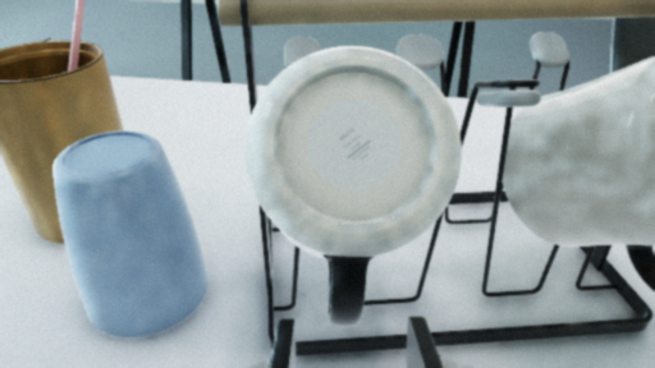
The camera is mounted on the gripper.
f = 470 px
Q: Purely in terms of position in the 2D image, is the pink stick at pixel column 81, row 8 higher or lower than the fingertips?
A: In the 2D image, the pink stick at pixel column 81, row 8 appears higher than the fingertips.
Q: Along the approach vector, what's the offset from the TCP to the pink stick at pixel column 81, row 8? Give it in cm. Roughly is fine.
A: It's 20 cm.
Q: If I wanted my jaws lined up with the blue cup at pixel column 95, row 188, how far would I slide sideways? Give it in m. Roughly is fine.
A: Estimate: 0.12 m left.
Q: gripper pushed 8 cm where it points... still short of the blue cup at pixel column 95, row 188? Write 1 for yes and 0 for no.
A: 0
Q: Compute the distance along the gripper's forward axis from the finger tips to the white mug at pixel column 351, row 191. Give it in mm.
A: About 11 mm along the axis.
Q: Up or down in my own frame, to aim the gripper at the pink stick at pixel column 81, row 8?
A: Move up.
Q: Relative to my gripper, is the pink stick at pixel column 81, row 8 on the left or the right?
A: From what I can see, left.
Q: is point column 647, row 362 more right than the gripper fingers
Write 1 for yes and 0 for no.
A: 1
